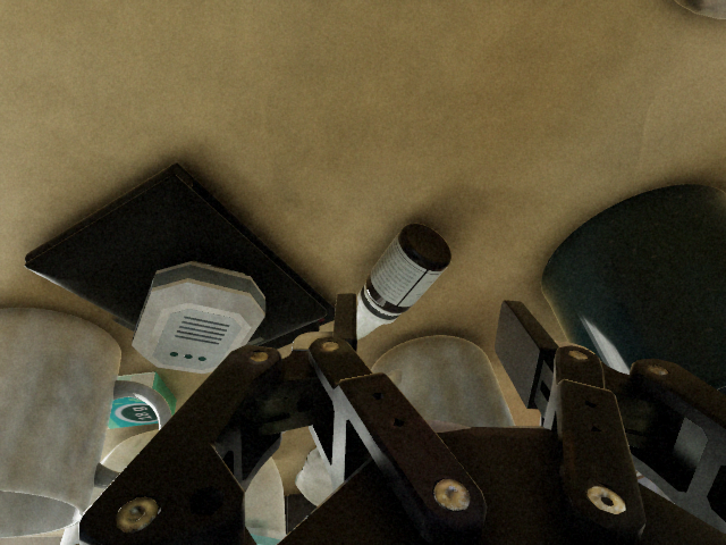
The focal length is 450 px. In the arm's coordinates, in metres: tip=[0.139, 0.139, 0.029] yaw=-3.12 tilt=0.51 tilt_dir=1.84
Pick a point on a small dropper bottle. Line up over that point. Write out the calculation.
Small dropper bottle: pixel (383, 283)
Spot straight below the gripper: (410, 261)
Offset right in the image ≈ -0.009 m
Offset up in the image ≈ -0.016 m
Image right, in the arm's axes = (cos(yaw), sin(yaw)) = (cos(-3.12), sin(-3.12)) = (-1.000, -0.022)
Image up, in the arm's axes = (-sin(yaw), cos(yaw)) = (0.022, -1.000)
Move = offset right × image right + offset up × image up = -0.009 × (-1.000, -0.022) + (-0.016) × (0.022, -1.000) = (0.009, 0.016) m
Target = tip + move = (0.139, 0.139) + (0.009, 0.016) = (0.148, 0.155) m
Length of the move = √(0.009² + 0.016²) = 0.018 m
Lined up already (within 0.02 m)? 0.018 < 0.02, so yes
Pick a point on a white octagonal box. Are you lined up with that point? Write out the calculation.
White octagonal box: pixel (204, 327)
Spot straight below the gripper: (410, 261)
Offset right in the image ≈ -0.086 m
Offset up in the image ≈ -0.017 m
Image right, in the arm's axes = (cos(yaw), sin(yaw)) = (cos(-3.12), sin(-3.12)) = (-1.000, -0.022)
Image up, in the arm's axes = (-sin(yaw), cos(yaw)) = (0.022, -1.000)
Move = offset right × image right + offset up × image up = -0.086 × (-1.000, -0.022) + (-0.017) × (0.022, -1.000) = (0.086, 0.019) m
Target = tip + move = (0.139, 0.139) + (0.086, 0.019) = (0.225, 0.158) m
Length of the move = √(0.086² + 0.019²) = 0.088 m
Lined up (within 0.02 m)? 0.088 ≥ 0.02, so no
